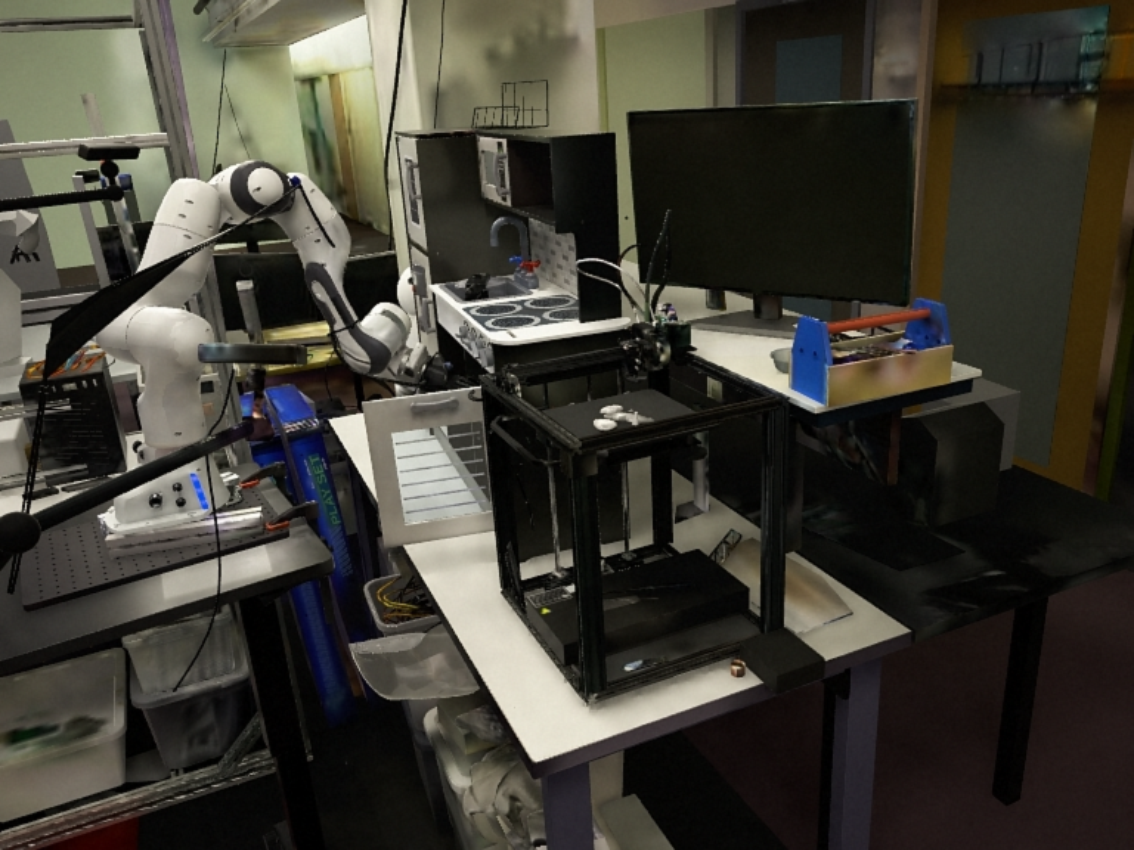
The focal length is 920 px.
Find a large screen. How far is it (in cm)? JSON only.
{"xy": [848, 166], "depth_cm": 172.2}
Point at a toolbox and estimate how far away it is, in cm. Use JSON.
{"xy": [840, 375], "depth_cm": 146.0}
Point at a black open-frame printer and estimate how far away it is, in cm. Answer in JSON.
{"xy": [617, 664], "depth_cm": 161.1}
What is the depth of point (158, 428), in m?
1.669
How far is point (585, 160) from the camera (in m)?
1.793
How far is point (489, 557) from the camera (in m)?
2.066
